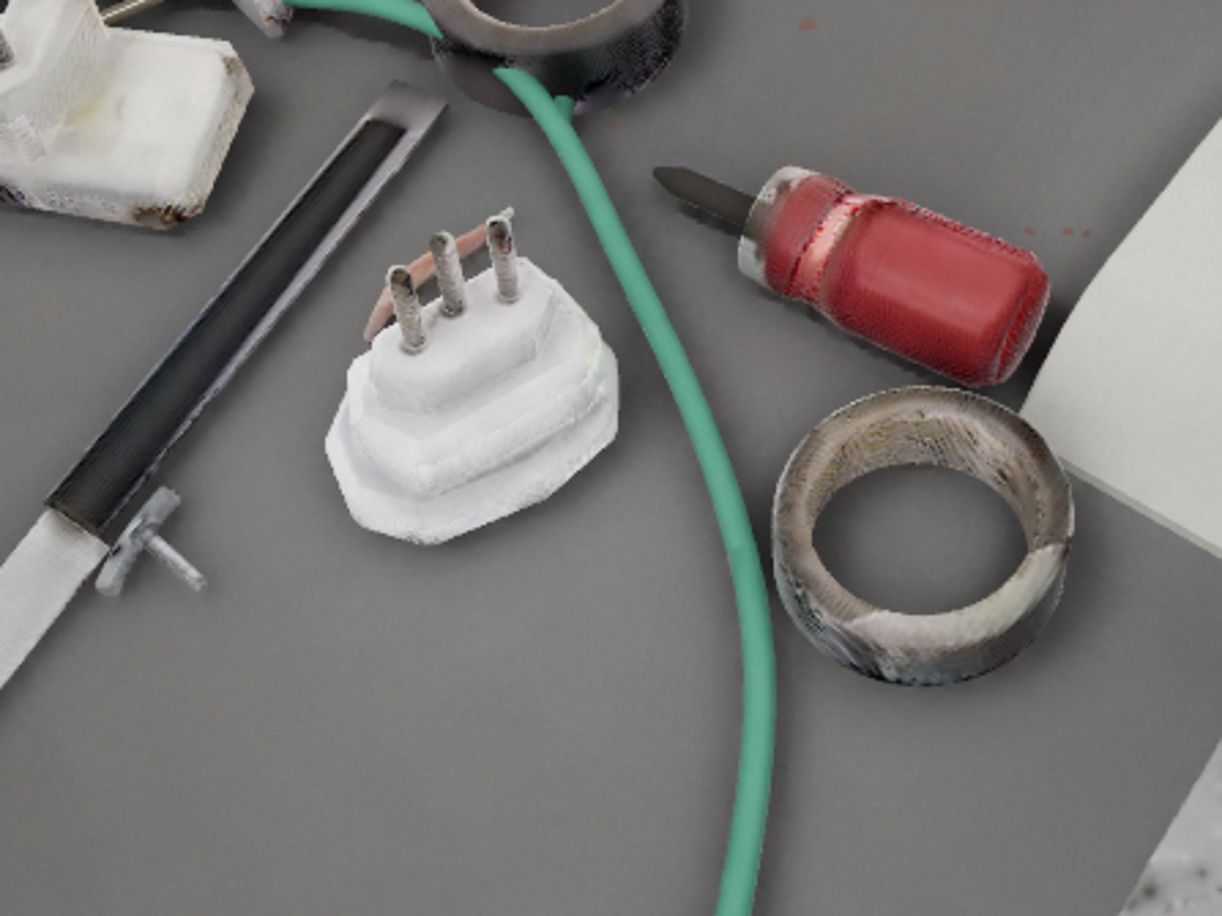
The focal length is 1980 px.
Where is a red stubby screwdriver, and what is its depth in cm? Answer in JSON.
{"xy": [949, 299], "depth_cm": 35.5}
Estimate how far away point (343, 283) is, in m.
0.401
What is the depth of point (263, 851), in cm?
32.6
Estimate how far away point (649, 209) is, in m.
0.405
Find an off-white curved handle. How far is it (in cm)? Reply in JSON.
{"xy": [1185, 288], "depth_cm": 34.2}
